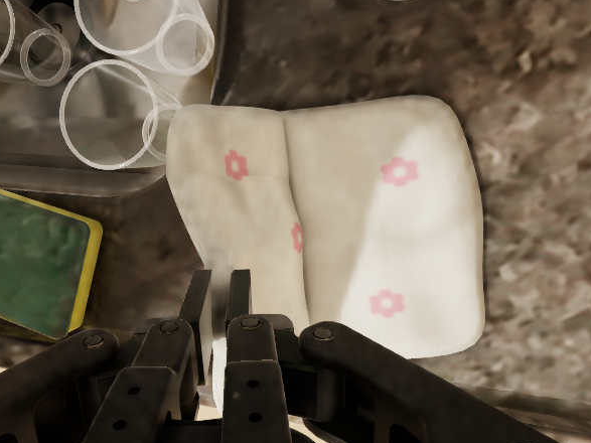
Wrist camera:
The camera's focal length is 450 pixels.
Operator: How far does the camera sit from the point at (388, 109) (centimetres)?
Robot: The depth is 25 centimetres.
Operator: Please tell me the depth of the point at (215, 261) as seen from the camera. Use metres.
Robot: About 0.16 metres.
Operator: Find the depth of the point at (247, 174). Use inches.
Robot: Around 9 inches.
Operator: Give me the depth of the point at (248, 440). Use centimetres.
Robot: That's 7 centimetres.
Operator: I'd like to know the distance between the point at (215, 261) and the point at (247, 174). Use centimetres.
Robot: Around 8 centimetres.
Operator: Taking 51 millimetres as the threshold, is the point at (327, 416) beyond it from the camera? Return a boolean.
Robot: True
